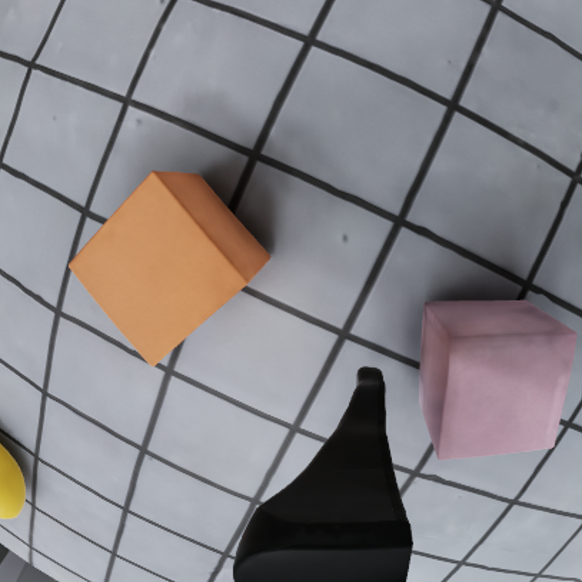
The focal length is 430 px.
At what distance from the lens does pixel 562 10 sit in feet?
0.333

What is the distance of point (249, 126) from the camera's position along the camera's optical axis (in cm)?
12.3

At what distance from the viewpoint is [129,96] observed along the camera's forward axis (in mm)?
124

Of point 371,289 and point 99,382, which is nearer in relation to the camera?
point 371,289

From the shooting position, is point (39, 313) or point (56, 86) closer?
point (56, 86)

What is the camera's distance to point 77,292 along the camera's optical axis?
0.142 meters

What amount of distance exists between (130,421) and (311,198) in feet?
0.349

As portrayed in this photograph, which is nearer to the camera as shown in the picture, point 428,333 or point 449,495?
point 428,333

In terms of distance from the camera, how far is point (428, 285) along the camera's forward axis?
12.9cm

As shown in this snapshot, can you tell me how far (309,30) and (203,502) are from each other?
174 millimetres

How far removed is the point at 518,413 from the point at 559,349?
2.0 centimetres

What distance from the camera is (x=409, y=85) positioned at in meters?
0.115

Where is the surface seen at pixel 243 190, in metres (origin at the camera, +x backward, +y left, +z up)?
(-0.128, 0.014, 0.030)

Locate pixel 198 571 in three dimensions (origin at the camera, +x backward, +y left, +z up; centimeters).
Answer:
(-17.3, 4.6, -13.2)

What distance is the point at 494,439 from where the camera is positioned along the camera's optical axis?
4.01 inches

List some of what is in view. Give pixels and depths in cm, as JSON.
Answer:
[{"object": "pink block", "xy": [468, 363], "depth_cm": 9.7}, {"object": "orange cube block", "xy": [142, 276], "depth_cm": 10.1}]

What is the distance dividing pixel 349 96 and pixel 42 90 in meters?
0.109

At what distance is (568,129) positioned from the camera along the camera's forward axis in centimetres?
11.1
